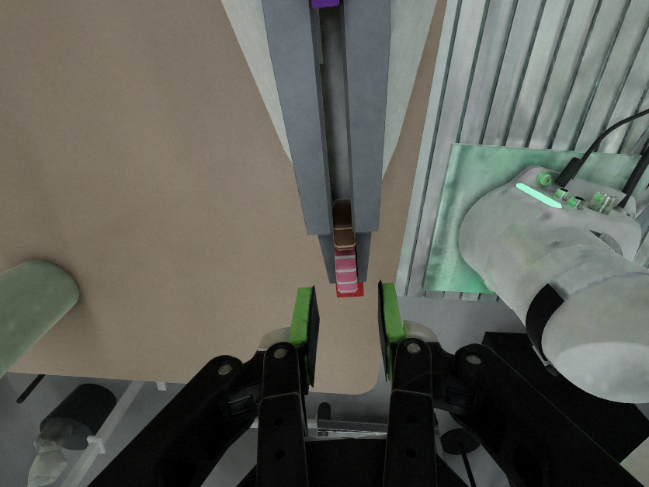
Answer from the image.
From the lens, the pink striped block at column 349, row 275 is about 0.174m away.
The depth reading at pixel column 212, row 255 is 0.356m.
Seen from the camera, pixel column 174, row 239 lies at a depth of 0.350m.
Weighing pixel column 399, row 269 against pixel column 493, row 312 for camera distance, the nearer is pixel column 399, row 269.
